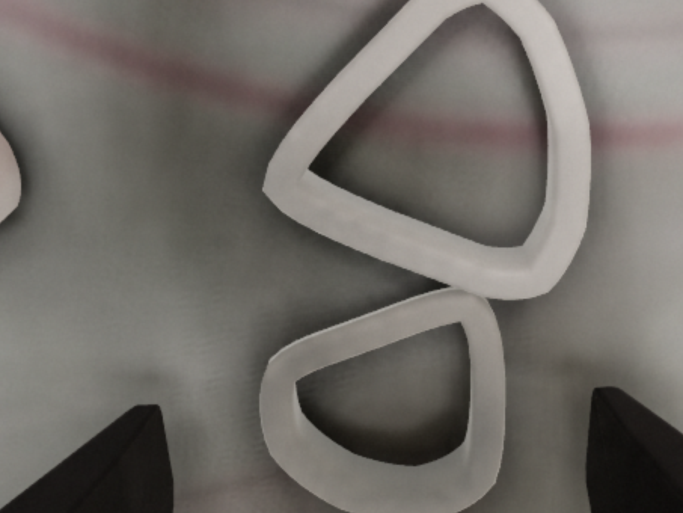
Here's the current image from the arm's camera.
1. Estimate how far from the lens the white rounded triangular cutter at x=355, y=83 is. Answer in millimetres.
104
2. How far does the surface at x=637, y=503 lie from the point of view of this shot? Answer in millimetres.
93
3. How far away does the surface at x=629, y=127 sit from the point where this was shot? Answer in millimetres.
113
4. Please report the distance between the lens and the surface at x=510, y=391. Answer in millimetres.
128
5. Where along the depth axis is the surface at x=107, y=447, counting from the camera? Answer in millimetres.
99
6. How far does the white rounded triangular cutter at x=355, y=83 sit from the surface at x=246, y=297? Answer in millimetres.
34
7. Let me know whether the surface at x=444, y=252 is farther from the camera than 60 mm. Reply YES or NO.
YES
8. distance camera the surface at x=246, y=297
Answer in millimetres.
124
